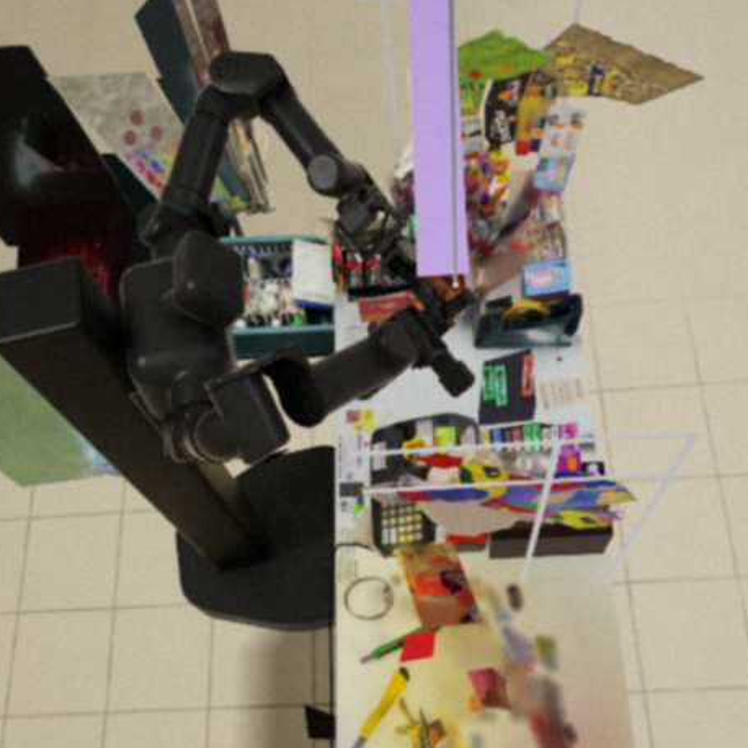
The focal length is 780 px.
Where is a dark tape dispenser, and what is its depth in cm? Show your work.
Location: (512, 322)
Opposite edges: (472, 323), (581, 319)
Span in the image = √((581 − 472)² + (323 − 319)²) = 109 px
Actual span ≈ 22.6 cm
Depth = focal length × actual span ÷ span in the image = 780 × 22.6 ÷ 109 = 161.7 cm
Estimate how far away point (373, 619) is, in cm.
150.6
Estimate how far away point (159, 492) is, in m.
1.855
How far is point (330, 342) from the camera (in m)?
1.819
